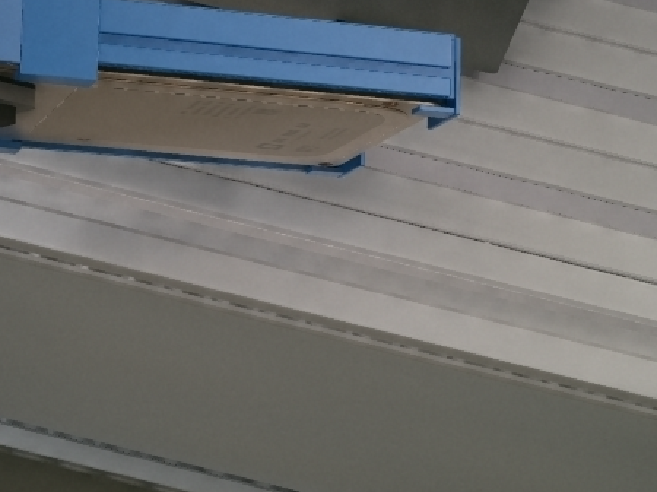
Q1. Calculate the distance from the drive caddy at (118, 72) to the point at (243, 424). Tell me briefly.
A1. I get 59.4 cm.

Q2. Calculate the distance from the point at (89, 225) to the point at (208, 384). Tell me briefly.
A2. I get 33.3 cm.

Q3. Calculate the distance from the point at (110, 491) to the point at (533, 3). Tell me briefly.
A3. I get 84.5 cm.

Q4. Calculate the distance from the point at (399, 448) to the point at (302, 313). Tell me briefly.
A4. I get 38.8 cm.

